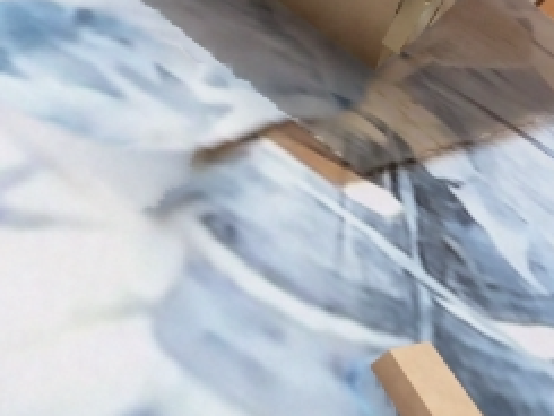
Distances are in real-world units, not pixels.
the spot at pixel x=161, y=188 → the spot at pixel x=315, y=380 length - 4.6 cm
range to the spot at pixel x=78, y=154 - 11.3 cm
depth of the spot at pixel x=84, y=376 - 8.1 cm
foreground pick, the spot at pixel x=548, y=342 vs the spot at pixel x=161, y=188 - the spot at pixel x=161, y=188
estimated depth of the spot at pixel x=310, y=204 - 13.9 cm
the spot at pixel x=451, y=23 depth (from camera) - 28.0 cm
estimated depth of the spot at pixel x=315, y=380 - 10.4 cm
